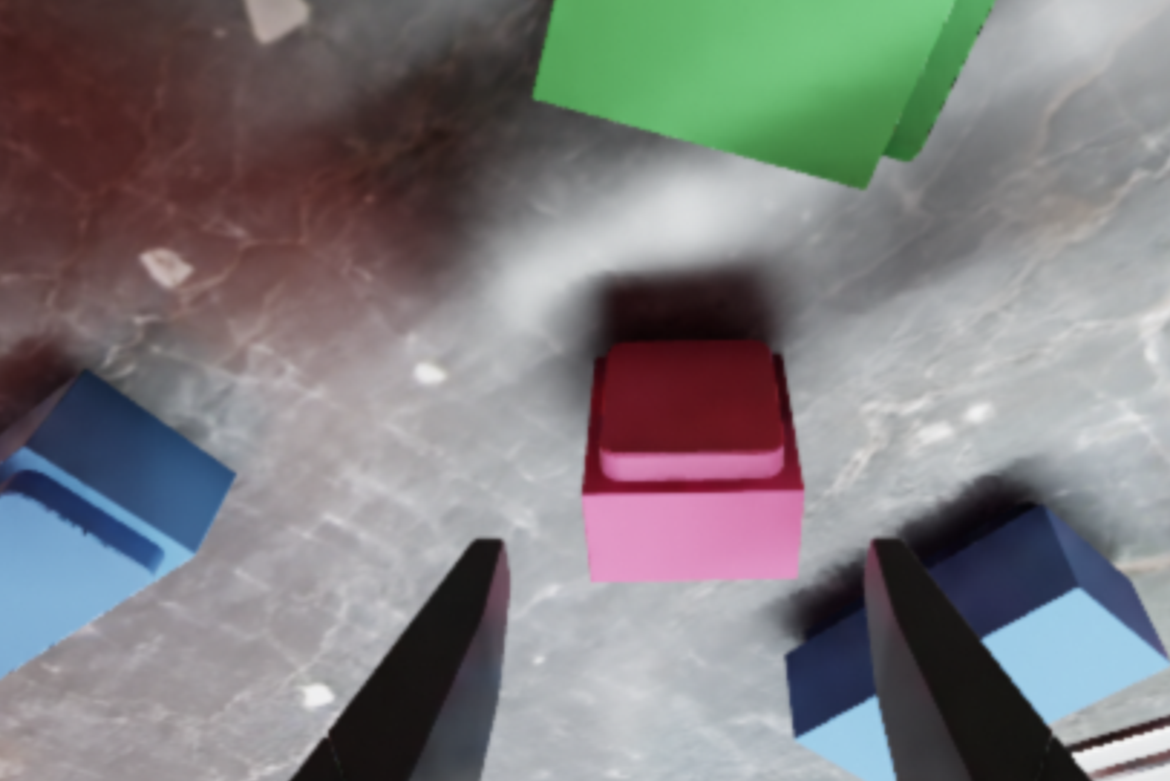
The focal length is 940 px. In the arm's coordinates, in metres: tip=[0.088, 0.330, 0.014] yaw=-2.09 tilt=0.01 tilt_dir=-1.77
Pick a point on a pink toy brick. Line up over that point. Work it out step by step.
Pink toy brick: pixel (730, 482)
Going straight down, the gripper lands at: (686, 529)
Gap right in the picture ≈ 0.007 m
Gap up in the picture ≈ 0.008 m
Picture right, in the arm's axes = (cos(yaw), sin(yaw)) = (cos(-2.09), sin(-2.09)) = (-0.496, -0.868)
Picture up, in the arm's axes = (-sin(yaw), cos(yaw)) = (0.868, -0.496)
Move = gap right · picture right + gap up · picture up = 0.007 · (-0.496, -0.868) + 0.008 · (0.868, -0.496) = (0.003, -0.010) m
New position = tip + move = (0.088, 0.330) + (0.003, -0.010) = (0.091, 0.320) m
Distance to move = √(0.003² + (-0.010)²) = 0.010 m
Lined up before the move (within 0.02 m)? 0.010 < 0.02, so yes
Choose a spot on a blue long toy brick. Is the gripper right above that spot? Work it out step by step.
Blue long toy brick: pixel (96, 543)
Going straight down, the gripper lands at: (686, 529)
Gap right in the picture ≈ -0.093 m
Gap up in the picture ≈ -0.011 m
Picture right, in the arm's axes = (cos(yaw), sin(yaw)) = (cos(-2.09), sin(-2.09)) = (-0.496, -0.868)
Picture up, in the arm's axes = (-sin(yaw), cos(yaw)) = (0.868, -0.496)
Move = gap right · picture right + gap up · picture up = -0.093 · (-0.496, -0.868) + (-0.011) · (0.868, -0.496) = (0.037, 0.086) m
New position = tip + move = (0.088, 0.330) + (0.037, 0.086) = (0.125, 0.416) m
Distance to move = √(0.037² + 0.086²) = 0.094 m
Lined up (within 0.02 m)? 0.094 ≥ 0.02, so no
